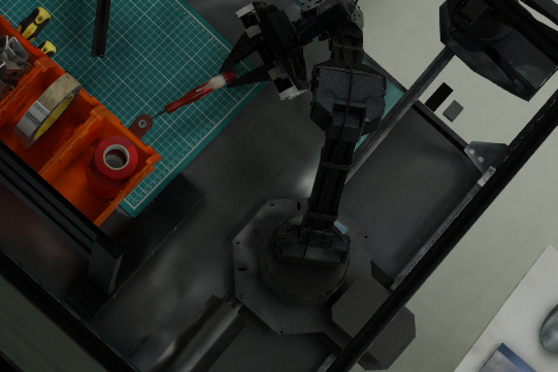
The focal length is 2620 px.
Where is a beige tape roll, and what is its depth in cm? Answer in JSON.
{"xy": [50, 114], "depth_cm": 363.9}
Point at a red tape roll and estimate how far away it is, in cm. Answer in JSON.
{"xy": [100, 181], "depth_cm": 366.7}
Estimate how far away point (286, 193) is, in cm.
397.8
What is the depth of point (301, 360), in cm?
392.8
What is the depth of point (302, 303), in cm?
386.8
